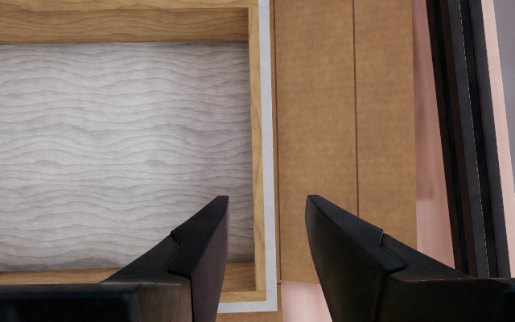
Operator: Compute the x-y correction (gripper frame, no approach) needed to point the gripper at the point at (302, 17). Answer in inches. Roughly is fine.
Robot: right: 1 in, then up: 3 in
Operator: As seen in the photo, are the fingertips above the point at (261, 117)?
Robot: no
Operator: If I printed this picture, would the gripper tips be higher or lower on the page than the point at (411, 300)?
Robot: higher
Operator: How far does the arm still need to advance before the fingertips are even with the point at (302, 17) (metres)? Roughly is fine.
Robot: 0.10 m
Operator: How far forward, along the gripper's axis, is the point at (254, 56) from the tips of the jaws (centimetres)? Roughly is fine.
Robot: 5 cm
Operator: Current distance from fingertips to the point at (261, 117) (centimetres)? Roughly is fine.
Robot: 5 cm
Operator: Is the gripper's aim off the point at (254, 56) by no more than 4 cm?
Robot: no
